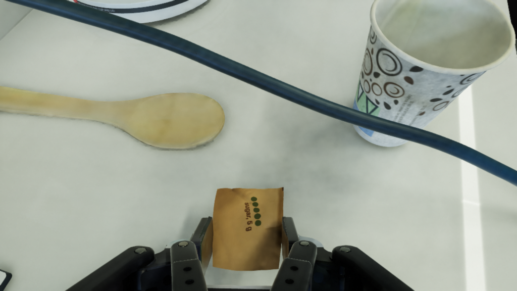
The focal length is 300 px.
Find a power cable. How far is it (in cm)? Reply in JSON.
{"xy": [234, 69], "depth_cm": 17.0}
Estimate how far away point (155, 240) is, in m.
0.243
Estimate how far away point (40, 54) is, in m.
0.355
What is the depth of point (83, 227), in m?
0.249
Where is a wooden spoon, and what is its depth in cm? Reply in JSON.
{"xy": [192, 120], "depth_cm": 29.7}
